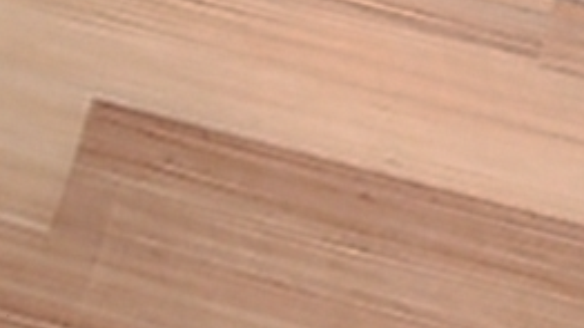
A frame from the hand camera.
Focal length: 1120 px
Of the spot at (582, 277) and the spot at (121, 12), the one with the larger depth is the spot at (121, 12).
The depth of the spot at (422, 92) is 24 cm.
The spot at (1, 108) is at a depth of 25 cm.
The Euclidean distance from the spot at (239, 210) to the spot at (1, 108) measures 6 cm.
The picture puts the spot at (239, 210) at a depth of 24 cm.
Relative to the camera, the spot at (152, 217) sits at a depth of 24 cm.
